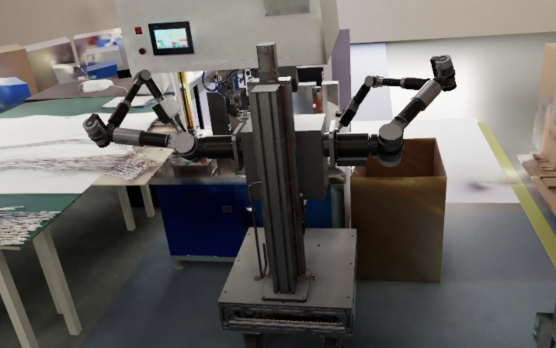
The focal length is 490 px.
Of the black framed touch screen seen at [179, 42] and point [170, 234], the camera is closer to the black framed touch screen seen at [179, 42].
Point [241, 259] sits 2.1 m from the camera.
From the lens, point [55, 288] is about 2.2 m away.
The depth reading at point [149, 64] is 2.3 m.
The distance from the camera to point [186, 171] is 2.4 m.
